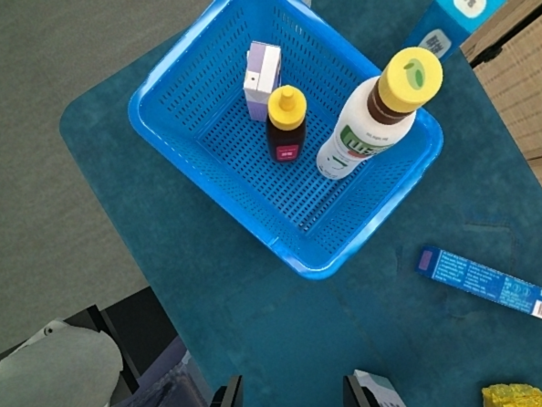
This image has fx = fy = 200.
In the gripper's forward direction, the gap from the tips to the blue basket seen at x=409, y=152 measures seven inches.
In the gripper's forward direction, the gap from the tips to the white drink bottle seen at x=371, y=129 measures two inches.
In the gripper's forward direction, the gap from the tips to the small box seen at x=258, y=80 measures six inches.
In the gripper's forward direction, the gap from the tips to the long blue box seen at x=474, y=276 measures eight inches.
